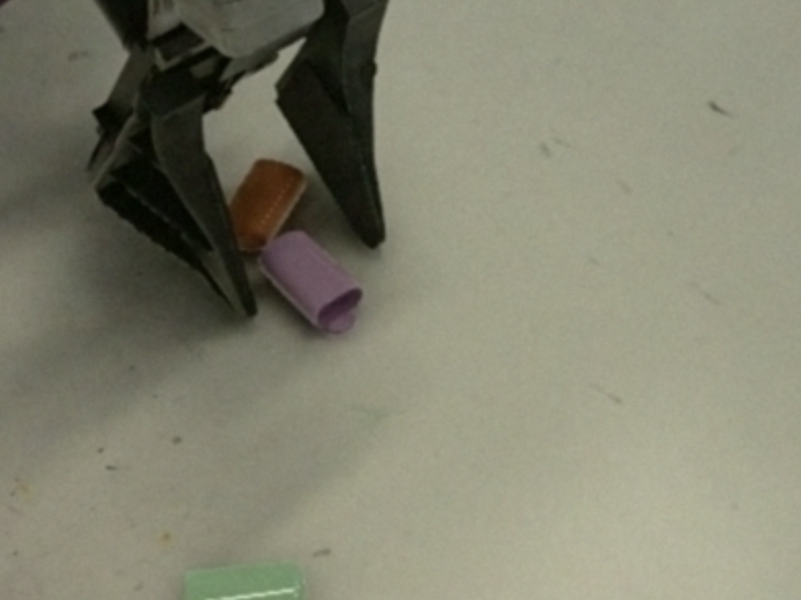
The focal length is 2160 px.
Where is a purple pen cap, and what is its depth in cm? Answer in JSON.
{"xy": [300, 275], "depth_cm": 84.8}
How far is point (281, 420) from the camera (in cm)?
82.0
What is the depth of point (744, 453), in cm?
81.5
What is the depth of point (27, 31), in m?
0.972
